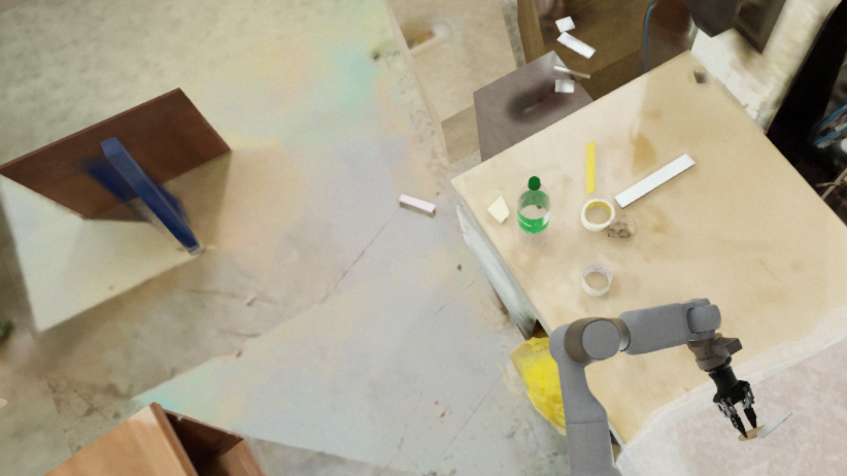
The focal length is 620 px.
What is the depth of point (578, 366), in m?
1.247
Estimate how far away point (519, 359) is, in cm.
230.4
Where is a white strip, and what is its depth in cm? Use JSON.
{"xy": [654, 182], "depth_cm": 187.8}
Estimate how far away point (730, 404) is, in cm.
143.1
